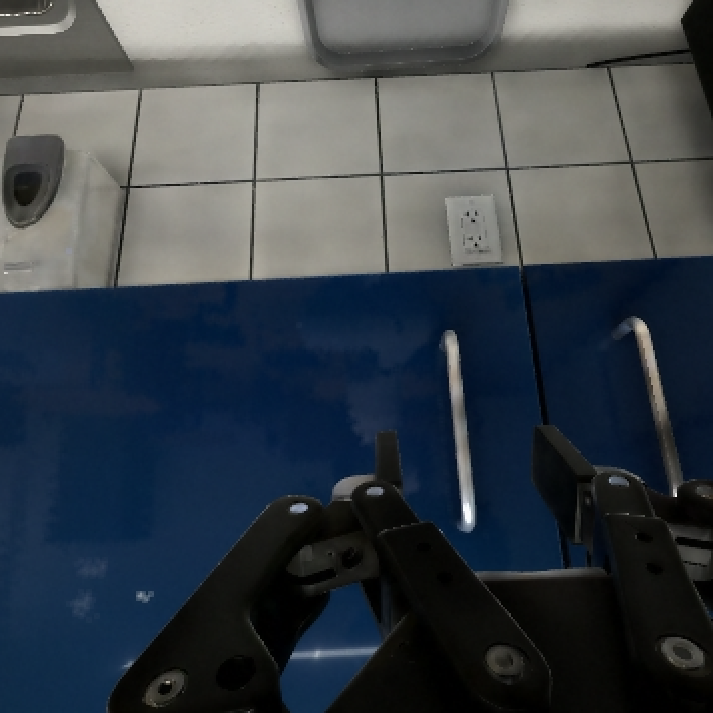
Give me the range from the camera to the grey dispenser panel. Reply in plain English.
In this image, the depth of the grey dispenser panel is roughly 63.3 centimetres.
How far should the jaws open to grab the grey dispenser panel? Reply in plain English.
The breadth of the grey dispenser panel is about 7.6 centimetres.
